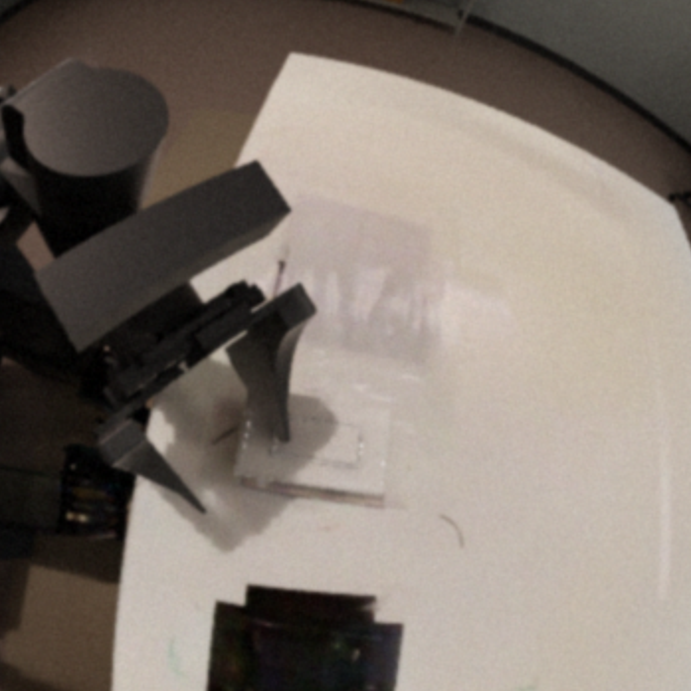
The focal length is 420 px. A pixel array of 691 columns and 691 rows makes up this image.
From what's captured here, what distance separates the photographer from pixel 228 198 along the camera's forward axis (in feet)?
0.46

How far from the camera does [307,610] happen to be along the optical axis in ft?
0.88

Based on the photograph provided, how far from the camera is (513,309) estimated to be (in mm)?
424

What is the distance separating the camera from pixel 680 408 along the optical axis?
1.434ft

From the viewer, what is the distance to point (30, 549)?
2.558ft

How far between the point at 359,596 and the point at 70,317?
28.2 centimetres

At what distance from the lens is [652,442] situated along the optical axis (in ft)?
1.32

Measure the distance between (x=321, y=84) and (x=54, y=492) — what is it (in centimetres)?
67.2

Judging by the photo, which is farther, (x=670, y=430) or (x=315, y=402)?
(x=670, y=430)

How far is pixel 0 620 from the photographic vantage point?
26.44 inches

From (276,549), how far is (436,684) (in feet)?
0.60

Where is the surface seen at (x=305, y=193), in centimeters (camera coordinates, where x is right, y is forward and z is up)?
(-4.1, 42.9, 16.5)

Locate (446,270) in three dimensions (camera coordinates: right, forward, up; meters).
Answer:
(0.105, 0.424, 0.080)

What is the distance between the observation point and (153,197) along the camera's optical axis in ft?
4.29

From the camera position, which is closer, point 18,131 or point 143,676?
point 18,131

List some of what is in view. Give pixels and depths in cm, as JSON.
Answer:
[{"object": "white switch rocker", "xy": [327, 446], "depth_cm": 29.3}]

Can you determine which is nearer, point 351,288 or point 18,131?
point 18,131

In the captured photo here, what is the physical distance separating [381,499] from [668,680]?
18.45 inches
